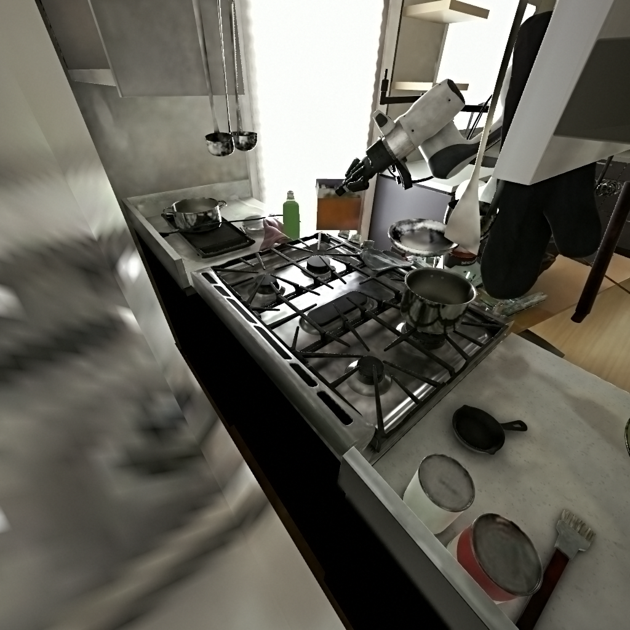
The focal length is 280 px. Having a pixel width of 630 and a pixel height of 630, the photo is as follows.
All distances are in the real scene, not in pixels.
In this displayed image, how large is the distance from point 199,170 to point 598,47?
1.665m

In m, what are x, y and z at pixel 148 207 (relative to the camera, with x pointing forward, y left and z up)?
(1.390, 0.812, 0.527)

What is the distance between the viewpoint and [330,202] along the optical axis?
860mm

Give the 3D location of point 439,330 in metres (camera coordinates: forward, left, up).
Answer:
(0.705, -0.308, -0.039)

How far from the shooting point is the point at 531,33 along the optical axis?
0.354 metres

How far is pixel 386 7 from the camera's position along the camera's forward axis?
1.651m

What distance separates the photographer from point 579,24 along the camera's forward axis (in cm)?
10.5

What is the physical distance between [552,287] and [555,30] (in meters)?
1.505

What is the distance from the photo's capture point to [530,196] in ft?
1.133

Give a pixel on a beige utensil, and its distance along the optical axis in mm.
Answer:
(462, 227), 281 mm

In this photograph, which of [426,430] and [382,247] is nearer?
[426,430]

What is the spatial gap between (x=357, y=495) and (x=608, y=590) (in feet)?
1.176

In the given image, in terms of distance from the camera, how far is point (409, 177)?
75.4 cm

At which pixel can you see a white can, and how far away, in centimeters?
[432, 495], 38.6 centimeters

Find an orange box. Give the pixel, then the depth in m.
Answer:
[338, 211], 0.881 m

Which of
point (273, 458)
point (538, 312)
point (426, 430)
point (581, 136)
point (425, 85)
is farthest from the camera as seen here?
point (425, 85)

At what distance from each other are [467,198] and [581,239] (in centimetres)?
13.2

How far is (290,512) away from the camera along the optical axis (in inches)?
46.29

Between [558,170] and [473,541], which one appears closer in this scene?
[558,170]

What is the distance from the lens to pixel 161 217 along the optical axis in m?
1.413
